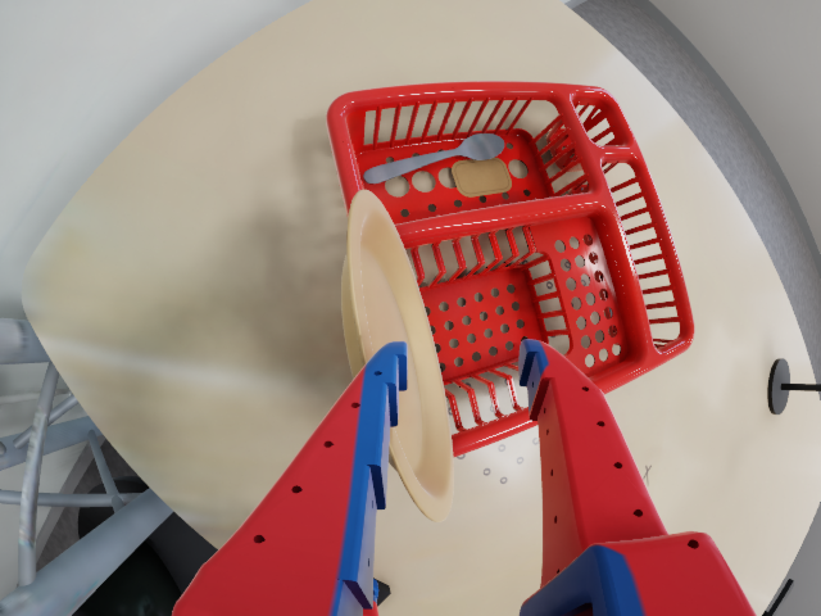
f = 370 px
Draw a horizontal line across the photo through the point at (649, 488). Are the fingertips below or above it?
In the photo, the fingertips are above the point at (649, 488).
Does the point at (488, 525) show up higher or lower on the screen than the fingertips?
The point at (488, 525) is lower in the image.
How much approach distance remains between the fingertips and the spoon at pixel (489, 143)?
About 287 mm along the axis.
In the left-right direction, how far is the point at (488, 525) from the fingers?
For the point at (488, 525): 59 mm to the right.
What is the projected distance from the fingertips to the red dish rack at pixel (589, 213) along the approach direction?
Roughly 203 mm ahead of the tips.
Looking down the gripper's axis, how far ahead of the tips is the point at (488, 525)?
62 mm in the pointing direction.
